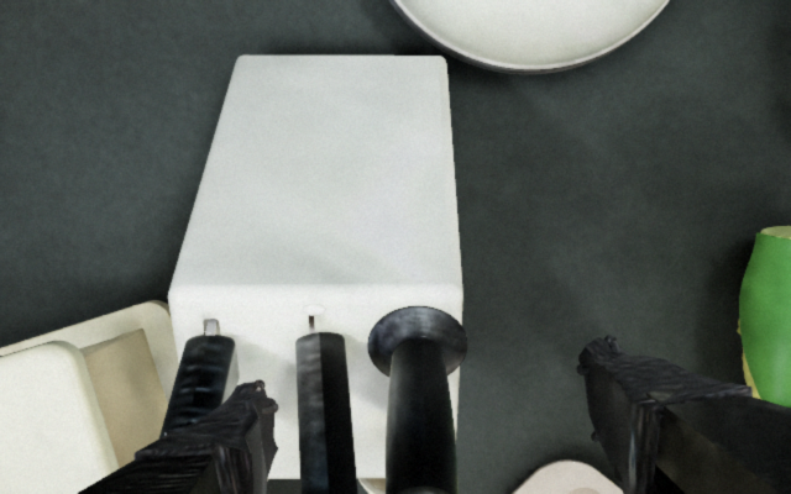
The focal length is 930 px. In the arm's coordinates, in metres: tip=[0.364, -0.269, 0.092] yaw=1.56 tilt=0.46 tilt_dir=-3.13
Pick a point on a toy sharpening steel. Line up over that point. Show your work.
Toy sharpening steel: at (396, 345)
Going straight down, the gripper lands at: (416, 333)
Error right in the picture ~ -0.005 m
Error up in the picture ~ -0.002 m
Picture right, in the arm's axes = (cos(yaw), sin(yaw)) = (cos(1.56), sin(1.56)) = (0.011, 1.000)
Picture up, in the arm's axes = (-sin(yaw), cos(yaw)) = (-1.000, 0.011)
Move = error right * picture right + error up * picture up = -0.005 * (0.011, 1.000) + (-0.002) * (-1.000, 0.011) = (0.002, -0.005) m
Goal = tip + move = (0.364, -0.269) + (0.002, -0.005) = (0.366, -0.274) m
Distance to move = sqrt(0.002**2 + (-0.005)**2) = 0.005 m
Already lined up (within 0.02 m)? 0.005 < 0.02, so yes
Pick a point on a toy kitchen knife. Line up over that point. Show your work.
Toy kitchen knife: at (318, 446)
Going straight down, the gripper lands at: (416, 333)
Error right in the picture ~ -0.023 m
Error up in the picture ~ -0.018 m
Picture right, in the arm's axes = (cos(yaw), sin(yaw)) = (cos(1.56), sin(1.56)) = (0.011, 1.000)
Picture up, in the arm's axes = (-sin(yaw), cos(yaw)) = (-1.000, 0.011)
Move = error right * picture right + error up * picture up = -0.023 * (0.011, 1.000) + (-0.018) * (-1.000, 0.011) = (0.018, -0.023) m
Goal = tip + move = (0.364, -0.269) + (0.018, -0.023) = (0.382, -0.292) m
Distance to move = sqrt(0.018**2 + (-0.023)**2) = 0.029 m
Already lined up (within 0.02 m)? 0.029 >= 0.02, so no
